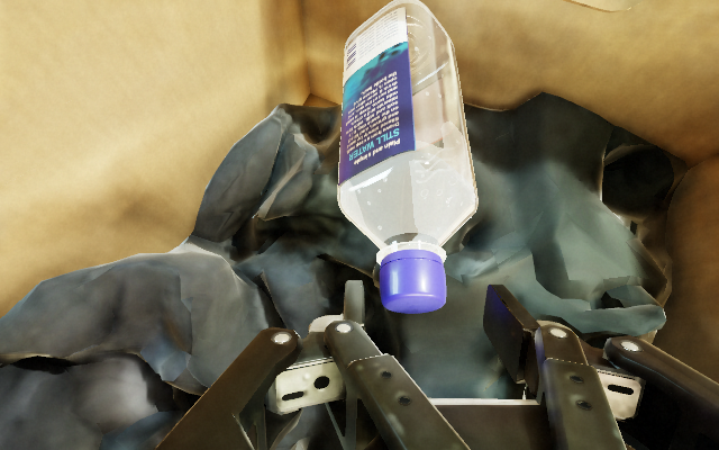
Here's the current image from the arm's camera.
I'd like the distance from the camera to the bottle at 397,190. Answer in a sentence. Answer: The distance between the lens and the bottle at 397,190 is 17.0cm.
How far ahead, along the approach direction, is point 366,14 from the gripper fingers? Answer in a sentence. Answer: Looking down the gripper's axis, the fingertips are behind point 366,14 by 14.7cm.
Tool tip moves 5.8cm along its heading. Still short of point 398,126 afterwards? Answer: No
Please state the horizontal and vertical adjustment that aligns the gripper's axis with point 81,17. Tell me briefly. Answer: The gripper should go 13.2cm left and 11.3cm up.
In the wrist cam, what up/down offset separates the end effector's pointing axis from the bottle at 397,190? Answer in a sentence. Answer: To line the gripper up with the bottle at 397,190 in its own frame, it must move 4.5cm up.
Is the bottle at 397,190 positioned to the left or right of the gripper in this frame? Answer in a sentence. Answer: To line up with the bottle at 397,190, the gripper must shift left.
